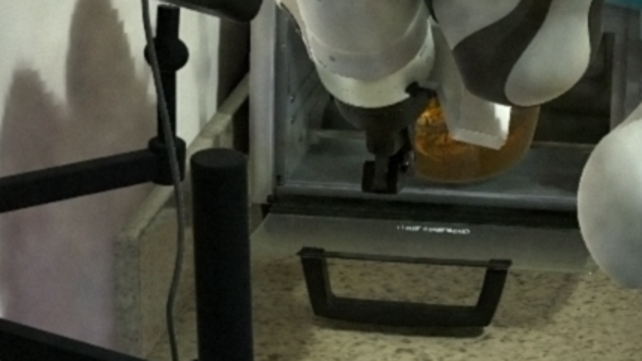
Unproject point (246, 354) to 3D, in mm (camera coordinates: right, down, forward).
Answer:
(-39, 92, 1554)

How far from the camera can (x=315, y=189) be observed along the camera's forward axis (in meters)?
2.446

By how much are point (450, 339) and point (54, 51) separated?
42.9 cm

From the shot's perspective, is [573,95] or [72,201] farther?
[573,95]

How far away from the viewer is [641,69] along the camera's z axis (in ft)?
7.751

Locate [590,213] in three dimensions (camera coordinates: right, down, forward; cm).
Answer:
(15.7, 1.9, 171.1)

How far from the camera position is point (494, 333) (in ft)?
7.465

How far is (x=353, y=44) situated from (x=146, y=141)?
0.287m

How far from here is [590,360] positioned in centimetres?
222.4

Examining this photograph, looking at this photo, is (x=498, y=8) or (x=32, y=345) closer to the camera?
(x=32, y=345)

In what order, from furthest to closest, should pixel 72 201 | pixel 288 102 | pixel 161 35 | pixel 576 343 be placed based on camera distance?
pixel 288 102 > pixel 576 343 > pixel 72 201 > pixel 161 35

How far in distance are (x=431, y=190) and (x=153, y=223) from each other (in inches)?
11.67

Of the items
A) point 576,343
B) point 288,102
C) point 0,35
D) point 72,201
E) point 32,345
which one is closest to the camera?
point 32,345

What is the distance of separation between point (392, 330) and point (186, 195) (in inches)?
7.79

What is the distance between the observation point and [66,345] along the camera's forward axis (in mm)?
1614

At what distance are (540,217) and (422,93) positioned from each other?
331 millimetres

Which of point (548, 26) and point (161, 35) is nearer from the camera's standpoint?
point (161, 35)

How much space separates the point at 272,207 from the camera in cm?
244.2

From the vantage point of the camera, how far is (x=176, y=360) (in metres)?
1.670

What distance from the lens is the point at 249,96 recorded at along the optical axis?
244.3cm

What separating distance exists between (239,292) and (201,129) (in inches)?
35.38

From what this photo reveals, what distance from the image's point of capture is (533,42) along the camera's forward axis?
77.49 inches

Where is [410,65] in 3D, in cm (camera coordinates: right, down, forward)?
(6.4, -8.2, 208.8)
